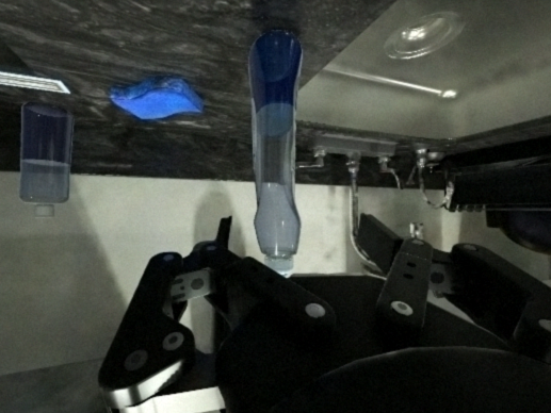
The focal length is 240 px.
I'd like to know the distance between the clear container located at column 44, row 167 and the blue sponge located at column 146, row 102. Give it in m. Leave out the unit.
0.203
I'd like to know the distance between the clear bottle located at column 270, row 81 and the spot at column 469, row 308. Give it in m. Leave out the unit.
0.204
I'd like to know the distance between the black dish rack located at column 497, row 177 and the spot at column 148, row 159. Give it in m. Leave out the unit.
0.866
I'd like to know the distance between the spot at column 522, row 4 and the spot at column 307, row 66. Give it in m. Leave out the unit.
0.388
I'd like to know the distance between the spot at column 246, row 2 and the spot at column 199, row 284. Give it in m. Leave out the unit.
0.217
